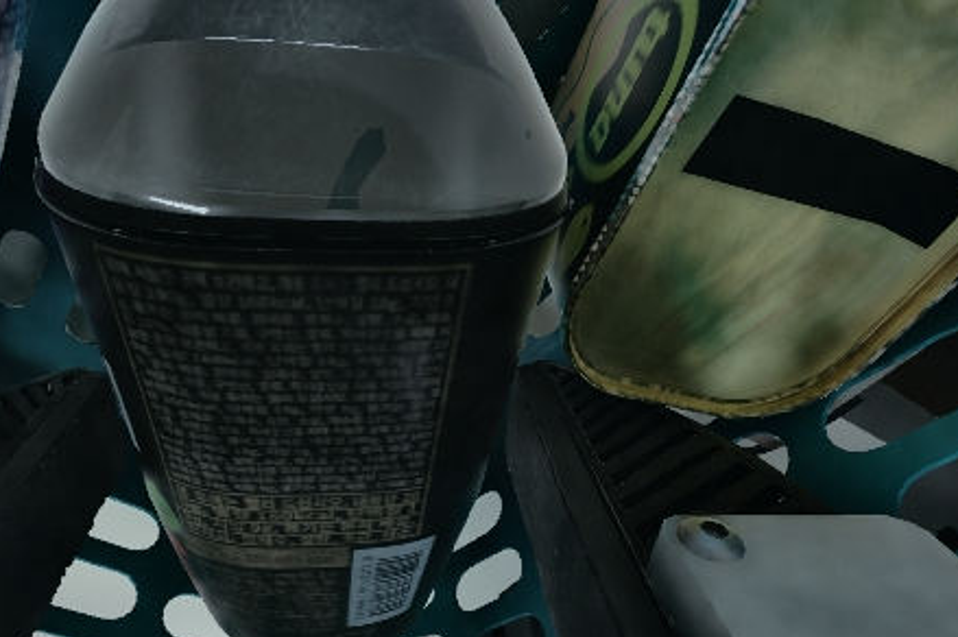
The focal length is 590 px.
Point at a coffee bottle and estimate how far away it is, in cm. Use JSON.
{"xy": [252, 269], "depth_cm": 6.2}
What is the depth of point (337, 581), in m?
0.11
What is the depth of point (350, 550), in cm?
10.1
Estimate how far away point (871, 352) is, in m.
0.10
